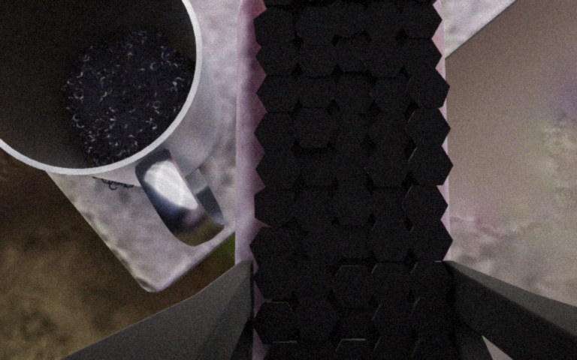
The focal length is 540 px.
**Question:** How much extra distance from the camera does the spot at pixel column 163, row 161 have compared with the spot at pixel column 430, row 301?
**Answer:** 71 millimeters

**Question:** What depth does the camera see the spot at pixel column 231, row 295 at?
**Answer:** 92 millimeters

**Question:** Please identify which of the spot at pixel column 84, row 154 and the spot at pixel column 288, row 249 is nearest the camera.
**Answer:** The spot at pixel column 288, row 249

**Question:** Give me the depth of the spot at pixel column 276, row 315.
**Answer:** 112 millimeters

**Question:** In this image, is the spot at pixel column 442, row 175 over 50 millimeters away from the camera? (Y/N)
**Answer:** Y

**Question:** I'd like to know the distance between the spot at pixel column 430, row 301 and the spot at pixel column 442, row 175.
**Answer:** 26 millimeters

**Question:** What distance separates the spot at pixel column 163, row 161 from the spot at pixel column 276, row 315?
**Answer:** 88 millimeters

